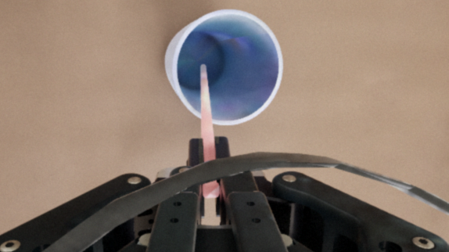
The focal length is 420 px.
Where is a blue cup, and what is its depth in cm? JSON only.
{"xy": [253, 67], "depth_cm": 33.9}
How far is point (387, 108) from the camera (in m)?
0.451
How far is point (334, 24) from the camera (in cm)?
42.1
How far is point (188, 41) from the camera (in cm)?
38.2
